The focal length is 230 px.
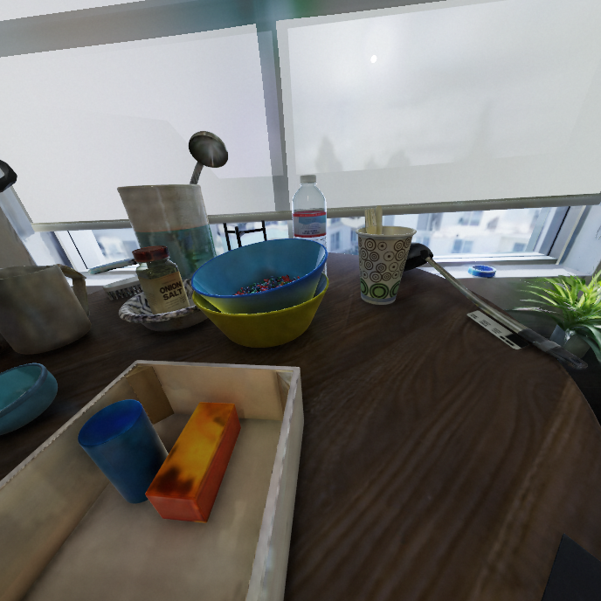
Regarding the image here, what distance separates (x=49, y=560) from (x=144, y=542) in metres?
0.047

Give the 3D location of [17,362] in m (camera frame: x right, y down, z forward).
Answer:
(-0.353, 0.078, 0.288)

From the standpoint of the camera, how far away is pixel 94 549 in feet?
0.409

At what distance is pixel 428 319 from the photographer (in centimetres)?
32.1

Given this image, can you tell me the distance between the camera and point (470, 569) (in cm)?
11.1

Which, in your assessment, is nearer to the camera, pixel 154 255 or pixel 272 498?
pixel 272 498

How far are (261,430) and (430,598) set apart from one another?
0.126 m

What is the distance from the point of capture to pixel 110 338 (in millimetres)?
325

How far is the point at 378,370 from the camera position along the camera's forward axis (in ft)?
0.779

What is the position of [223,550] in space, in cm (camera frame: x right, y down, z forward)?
(-4.1, 13.4, 12.0)

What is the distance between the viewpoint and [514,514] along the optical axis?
128mm

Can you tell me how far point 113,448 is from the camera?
0.394 feet

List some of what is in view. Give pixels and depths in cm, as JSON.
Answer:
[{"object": "blue bowl", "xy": [239, 266], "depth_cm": 35.9}, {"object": "blue cylinder block", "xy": [123, 436], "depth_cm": 12.2}, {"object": "white pitcher mug", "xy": [24, 297], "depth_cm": 27.2}, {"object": "plastic water bottle", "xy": [309, 203], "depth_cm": 38.1}, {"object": "yellow bowl", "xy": [283, 328], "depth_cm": 25.3}, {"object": "potted plant", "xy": [585, 321], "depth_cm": 70.9}]

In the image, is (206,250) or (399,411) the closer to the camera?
(399,411)

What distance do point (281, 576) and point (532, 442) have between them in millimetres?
193

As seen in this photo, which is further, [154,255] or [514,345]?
[154,255]

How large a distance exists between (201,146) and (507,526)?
0.590 metres

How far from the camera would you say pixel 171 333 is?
32.8 cm
